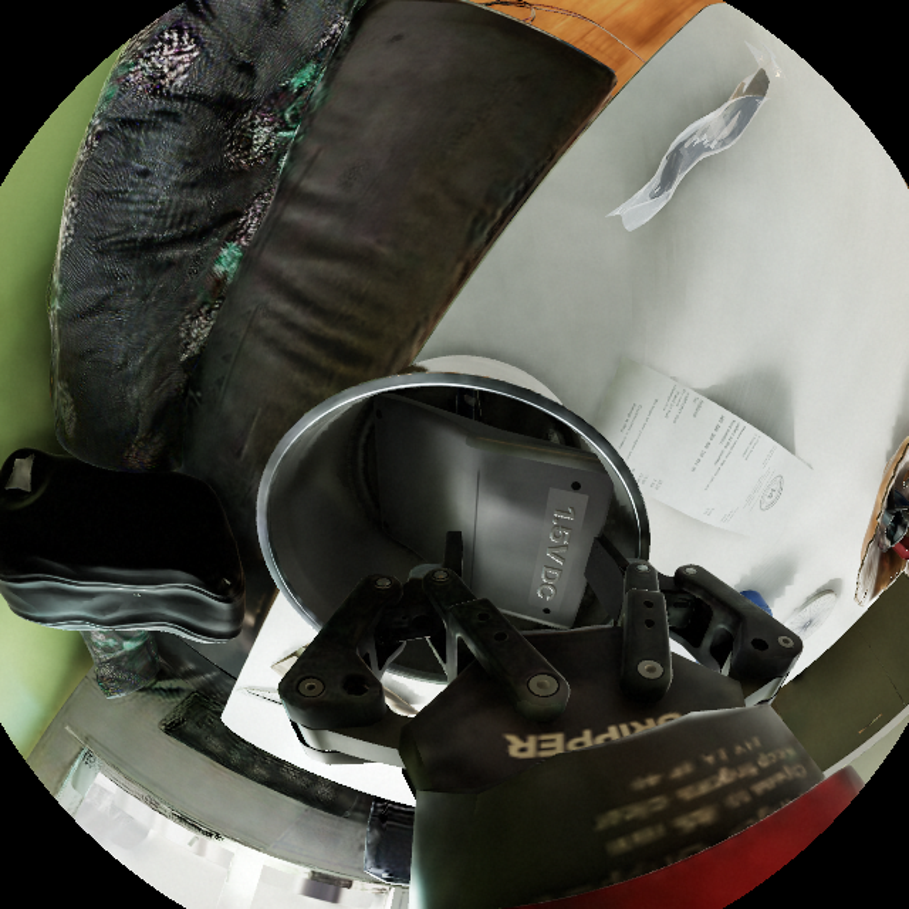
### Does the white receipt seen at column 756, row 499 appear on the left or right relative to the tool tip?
right

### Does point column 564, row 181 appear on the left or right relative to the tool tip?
right

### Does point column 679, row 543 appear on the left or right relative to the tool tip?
right

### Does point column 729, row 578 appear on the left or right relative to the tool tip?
right

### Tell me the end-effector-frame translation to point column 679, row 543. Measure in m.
right by 0.147, down by 0.045 and forward by 0.075

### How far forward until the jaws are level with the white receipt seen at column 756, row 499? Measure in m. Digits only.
0.052

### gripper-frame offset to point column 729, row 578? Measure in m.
right by 0.223, down by 0.092 and forward by 0.078

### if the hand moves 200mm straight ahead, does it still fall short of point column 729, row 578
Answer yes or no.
no

